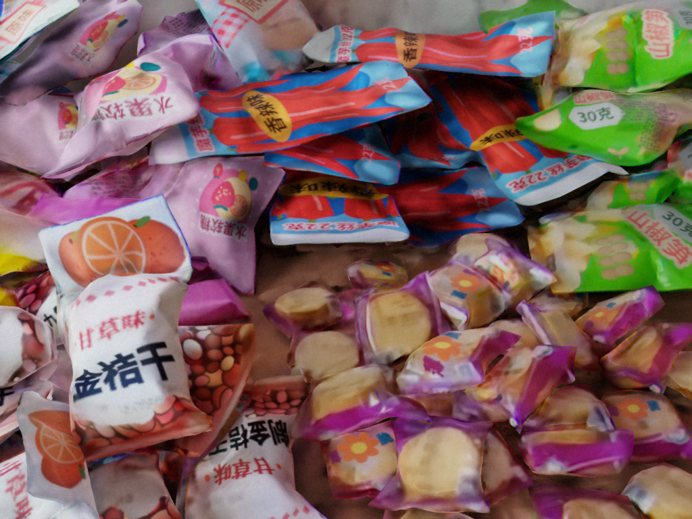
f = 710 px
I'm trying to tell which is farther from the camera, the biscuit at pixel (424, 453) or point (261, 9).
Point (261, 9) is more distant.
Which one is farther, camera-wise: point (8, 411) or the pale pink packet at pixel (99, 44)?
Looks like the pale pink packet at pixel (99, 44).
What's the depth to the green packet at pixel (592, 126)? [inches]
22 inches from the camera.
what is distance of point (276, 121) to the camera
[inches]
Around 20 inches.
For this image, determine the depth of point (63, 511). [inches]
The camera is 12 inches from point (63, 511).
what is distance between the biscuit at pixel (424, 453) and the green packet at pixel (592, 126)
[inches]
Just about 13 inches.
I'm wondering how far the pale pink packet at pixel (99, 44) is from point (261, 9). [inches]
The distance is about 5 inches.
